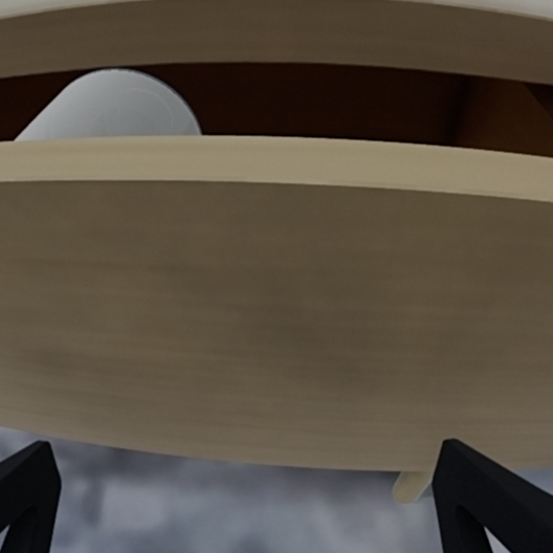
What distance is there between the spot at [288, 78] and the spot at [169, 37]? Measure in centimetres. The spot at [288, 78] and the spot at [169, 37] are 16.4 cm apart.
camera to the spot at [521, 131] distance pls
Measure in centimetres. The camera is separated from the spot at [521, 131] by 17.4 cm.
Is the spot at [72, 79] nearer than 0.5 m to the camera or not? Yes
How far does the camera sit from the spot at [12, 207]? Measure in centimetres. The range from the camera to the spot at [12, 207] is 8.1 cm.
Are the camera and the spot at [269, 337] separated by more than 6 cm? Yes
